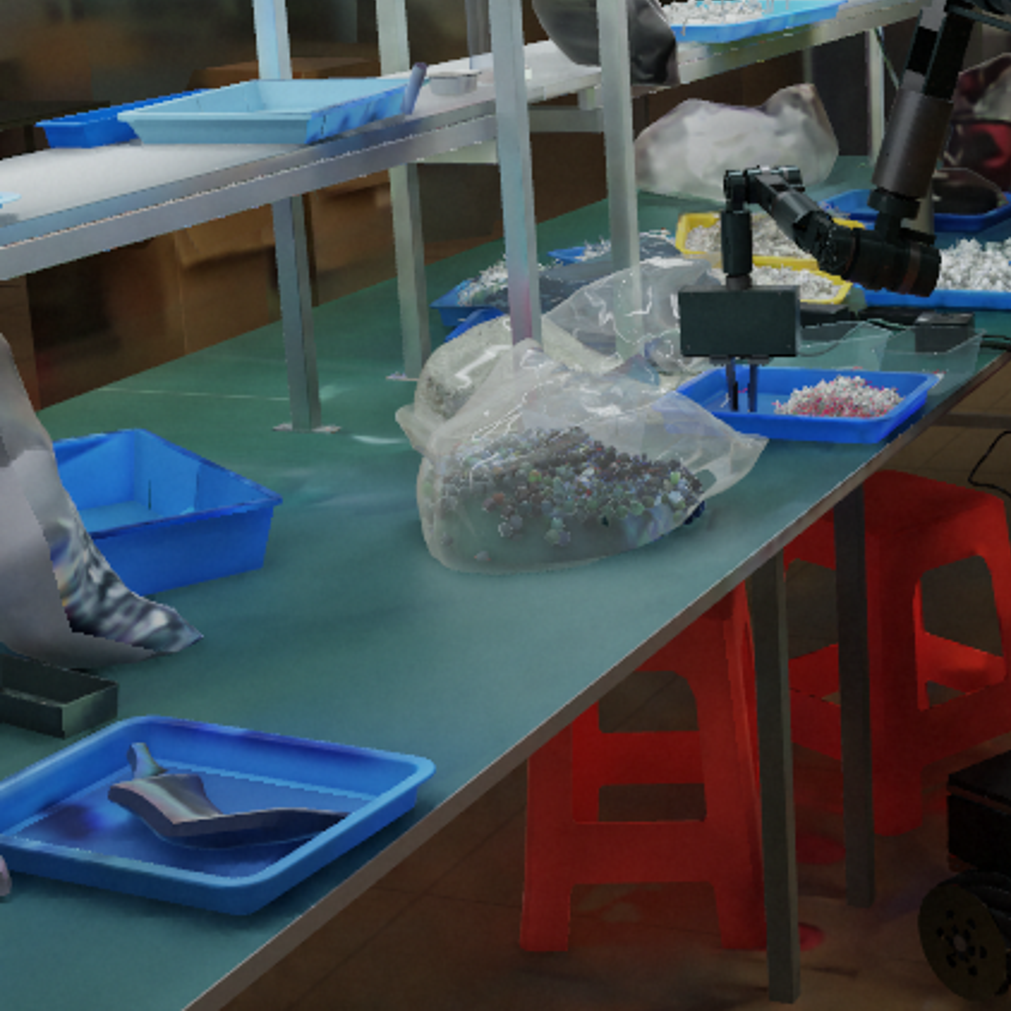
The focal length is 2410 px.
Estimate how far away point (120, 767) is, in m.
2.027
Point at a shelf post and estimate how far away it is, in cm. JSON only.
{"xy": [506, 61], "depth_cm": 292.2}
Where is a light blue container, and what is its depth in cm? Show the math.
Location: (286, 120)
Edge pixels: (132, 127), (419, 97)
Size in the image = sqrt((419 - 132)**2 + (127 - 97)**2) = 289 px
Physical size ~ 32.4 cm
Depth = focal length * physical size / size in the image = 2410 * 32.4 / 289 = 270.2 cm
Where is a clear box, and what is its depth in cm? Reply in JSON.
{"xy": [916, 346], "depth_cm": 336.1}
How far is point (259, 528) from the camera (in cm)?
255.7
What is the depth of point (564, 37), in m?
3.291
